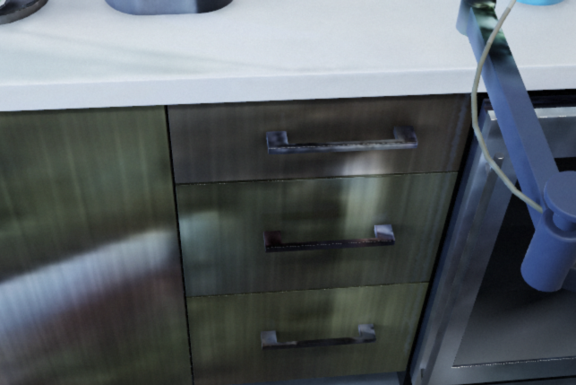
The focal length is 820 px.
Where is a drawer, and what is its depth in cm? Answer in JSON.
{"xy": [313, 332], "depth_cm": 151.0}
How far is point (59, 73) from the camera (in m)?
1.023
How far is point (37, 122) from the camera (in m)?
1.065
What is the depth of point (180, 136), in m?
1.114
